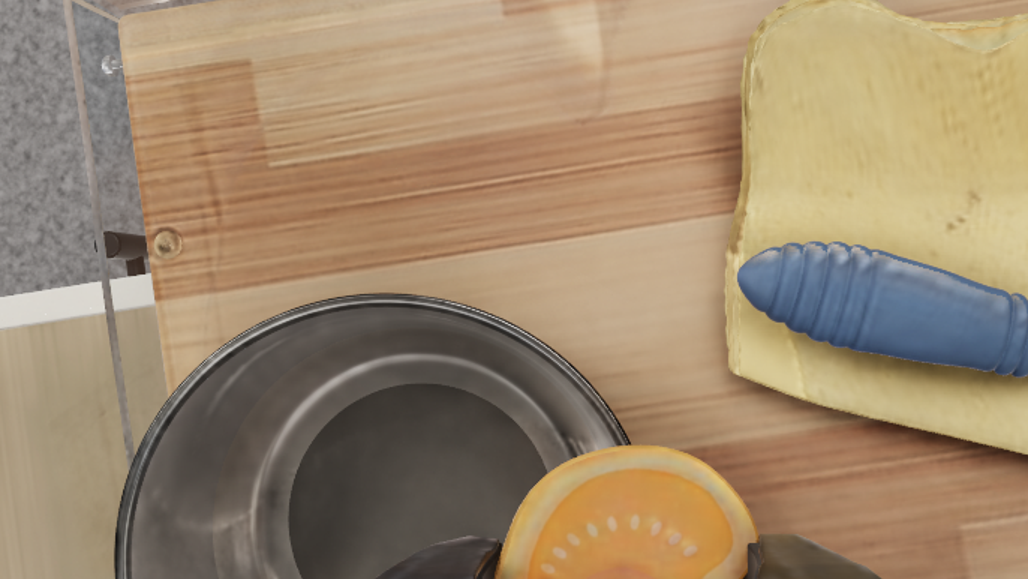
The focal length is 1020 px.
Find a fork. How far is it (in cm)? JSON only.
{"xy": [877, 288], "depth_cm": 24.3}
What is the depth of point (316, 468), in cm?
27.1
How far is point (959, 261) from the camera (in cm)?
26.1
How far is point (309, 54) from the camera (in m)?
0.276
